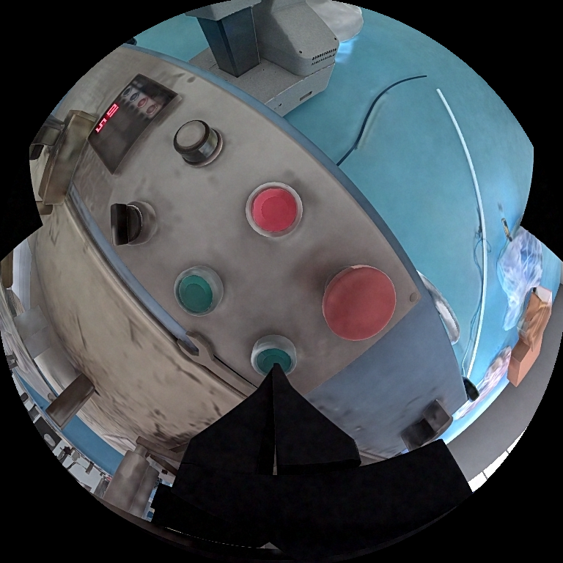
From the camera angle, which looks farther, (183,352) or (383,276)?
(183,352)

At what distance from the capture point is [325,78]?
0.496 metres

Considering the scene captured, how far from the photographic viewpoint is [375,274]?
3.34 inches

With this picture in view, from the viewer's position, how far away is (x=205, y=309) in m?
0.112

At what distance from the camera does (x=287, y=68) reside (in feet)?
1.351

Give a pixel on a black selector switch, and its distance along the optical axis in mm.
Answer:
[124,219], 88 mm

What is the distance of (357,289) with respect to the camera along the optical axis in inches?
3.35

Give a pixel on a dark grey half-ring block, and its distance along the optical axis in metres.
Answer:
(418, 431), 0.158 metres

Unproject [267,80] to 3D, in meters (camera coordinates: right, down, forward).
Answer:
(-0.049, -0.724, 0.442)

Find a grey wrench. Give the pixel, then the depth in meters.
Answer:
[215, 366], 0.131 meters

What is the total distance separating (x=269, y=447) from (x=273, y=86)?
856 millimetres

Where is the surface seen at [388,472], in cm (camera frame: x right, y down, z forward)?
(2.5, 4.4, 2.5)

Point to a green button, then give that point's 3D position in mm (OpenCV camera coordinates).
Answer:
(193, 287), at (-52, 4, 108)

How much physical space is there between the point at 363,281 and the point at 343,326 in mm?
24

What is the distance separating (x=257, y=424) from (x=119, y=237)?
117mm

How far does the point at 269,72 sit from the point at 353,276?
84.3 cm

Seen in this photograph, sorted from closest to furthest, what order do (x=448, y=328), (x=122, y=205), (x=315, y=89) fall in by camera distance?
(x=122, y=205)
(x=448, y=328)
(x=315, y=89)

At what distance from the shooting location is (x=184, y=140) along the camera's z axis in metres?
0.078

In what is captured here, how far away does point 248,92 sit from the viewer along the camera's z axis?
45.8 centimetres

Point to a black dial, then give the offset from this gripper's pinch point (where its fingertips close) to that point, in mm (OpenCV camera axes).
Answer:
(199, 146), offset (-40, -125, -28)

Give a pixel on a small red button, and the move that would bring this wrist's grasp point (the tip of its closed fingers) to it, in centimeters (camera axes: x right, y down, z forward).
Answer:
(265,211), offset (-0.5, -9.0, -1.1)

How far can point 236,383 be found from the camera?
0.443ft

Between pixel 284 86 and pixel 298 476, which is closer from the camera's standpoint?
pixel 298 476
